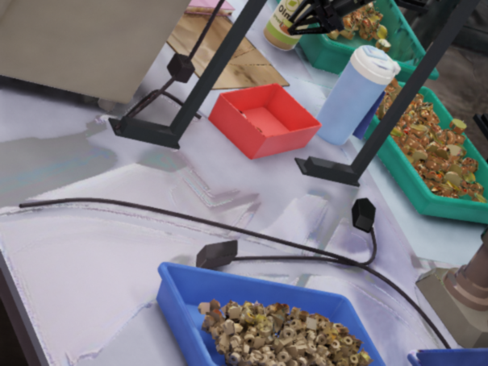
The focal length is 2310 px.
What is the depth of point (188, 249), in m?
3.715
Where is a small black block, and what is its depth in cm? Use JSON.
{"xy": [359, 208], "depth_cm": 410.0}
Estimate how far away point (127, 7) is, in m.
3.764
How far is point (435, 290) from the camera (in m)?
3.996
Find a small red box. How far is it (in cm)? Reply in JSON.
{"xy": [269, 107], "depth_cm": 423.2}
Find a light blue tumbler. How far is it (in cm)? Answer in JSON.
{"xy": [358, 99], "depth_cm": 421.5}
